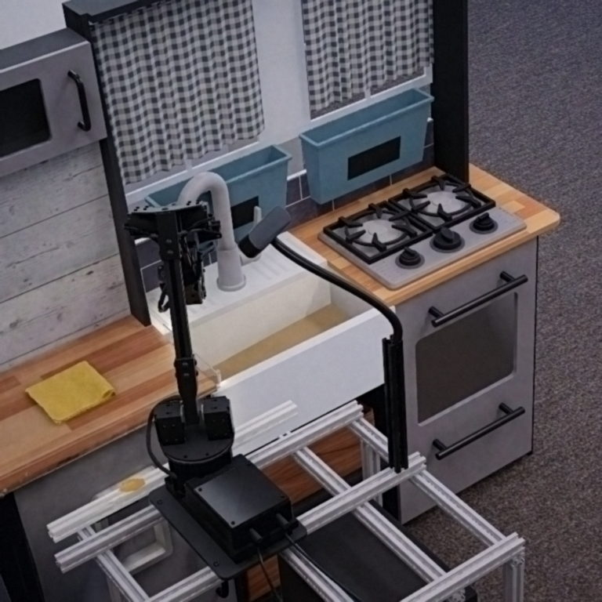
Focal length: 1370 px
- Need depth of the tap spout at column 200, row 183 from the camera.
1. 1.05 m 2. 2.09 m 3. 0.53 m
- 2
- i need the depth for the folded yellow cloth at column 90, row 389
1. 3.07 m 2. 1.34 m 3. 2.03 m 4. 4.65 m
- 3
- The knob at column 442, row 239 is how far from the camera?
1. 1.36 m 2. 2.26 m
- 2
